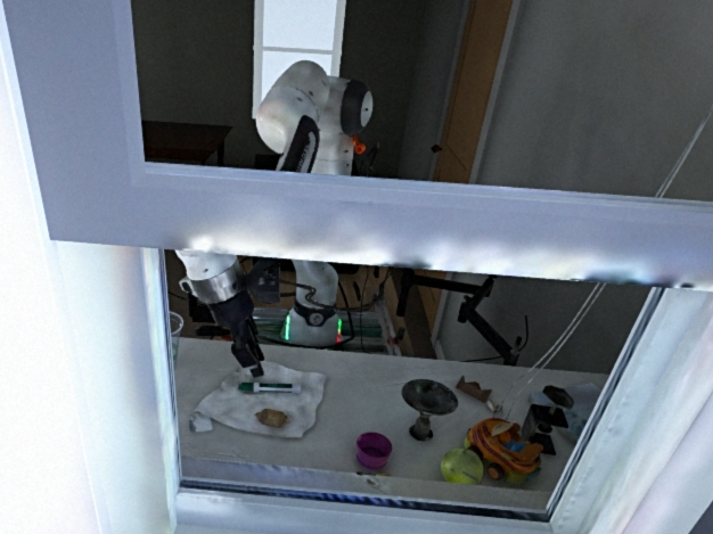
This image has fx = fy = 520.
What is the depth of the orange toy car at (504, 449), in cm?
90.2
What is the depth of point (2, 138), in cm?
37.7
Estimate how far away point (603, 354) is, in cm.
137.7
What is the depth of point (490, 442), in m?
0.85
